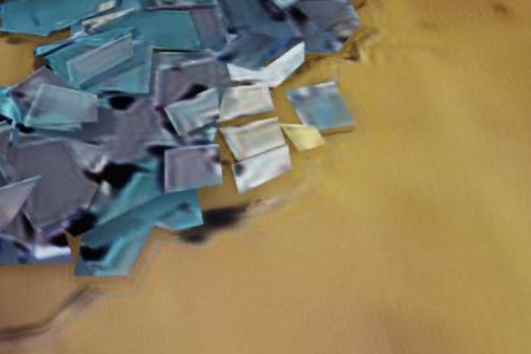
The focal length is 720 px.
<question>Teleop here, how wide is the mauve-grey square scrap at x=204, y=164 so I can set the jaws?</question>
<answer>About 2.8 cm.</answer>
<question>If I'm looking through this camera, how far away is the mauve-grey square scrap at x=204, y=164?</question>
<answer>I'd estimate 35.9 cm.</answer>
